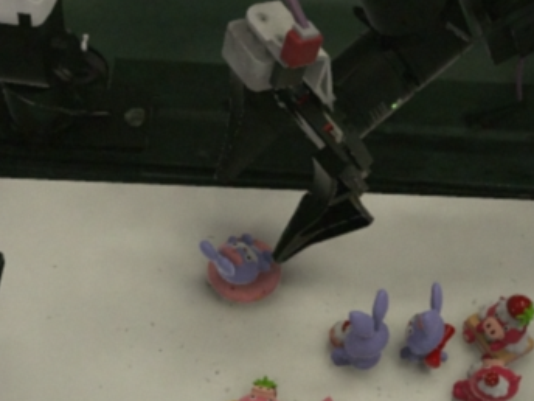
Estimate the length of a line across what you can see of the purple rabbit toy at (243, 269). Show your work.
Real size ≈ 5.8 cm
Endpoints: (233, 236), (253, 301)
Size in pixels = sqrt((253 - 233)^2 + (301 - 236)^2) = 68 px
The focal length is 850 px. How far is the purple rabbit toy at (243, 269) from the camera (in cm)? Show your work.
Distance from the camera = focal length * real size / size in pixels = 850 * 5.8 / 68 = 72.5 cm
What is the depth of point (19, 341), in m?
0.699
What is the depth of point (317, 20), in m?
0.914
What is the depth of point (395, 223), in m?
0.785
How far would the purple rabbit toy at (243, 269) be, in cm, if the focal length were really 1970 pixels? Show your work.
Distance from the camera = focal length * real size / size in pixels = 1970 * 5.8 / 68 = 168.0 cm
